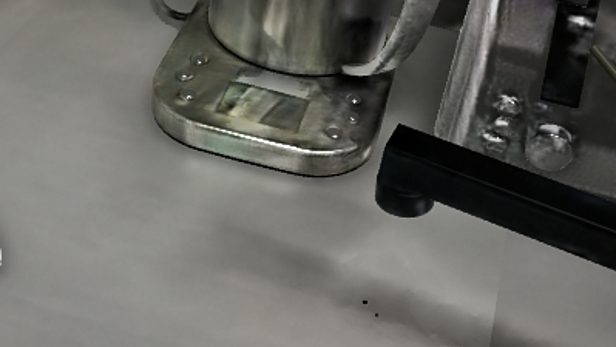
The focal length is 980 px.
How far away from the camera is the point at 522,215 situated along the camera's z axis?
0.442 meters

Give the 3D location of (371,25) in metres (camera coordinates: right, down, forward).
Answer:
(0.047, -0.110, 0.732)

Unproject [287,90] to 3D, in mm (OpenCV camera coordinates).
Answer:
(-15, -61, 718)

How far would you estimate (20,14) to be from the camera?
793mm

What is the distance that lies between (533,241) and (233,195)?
202mm

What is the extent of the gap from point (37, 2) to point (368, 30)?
28.6 cm

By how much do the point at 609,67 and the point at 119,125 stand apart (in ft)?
1.300

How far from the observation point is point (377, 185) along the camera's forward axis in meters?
0.463

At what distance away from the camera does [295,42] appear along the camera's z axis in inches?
28.15

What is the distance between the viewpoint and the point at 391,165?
1.494 ft

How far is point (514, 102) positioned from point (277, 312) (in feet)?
0.679

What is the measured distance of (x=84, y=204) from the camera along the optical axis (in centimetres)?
63.4

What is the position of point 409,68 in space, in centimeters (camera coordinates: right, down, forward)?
(8.3, -8.6, 81.4)

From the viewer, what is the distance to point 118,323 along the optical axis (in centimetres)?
56.4

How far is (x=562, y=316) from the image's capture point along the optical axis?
0.623m

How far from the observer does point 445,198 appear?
1.488 ft

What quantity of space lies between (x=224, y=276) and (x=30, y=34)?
0.975 feet

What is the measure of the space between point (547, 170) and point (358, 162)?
0.415 ft
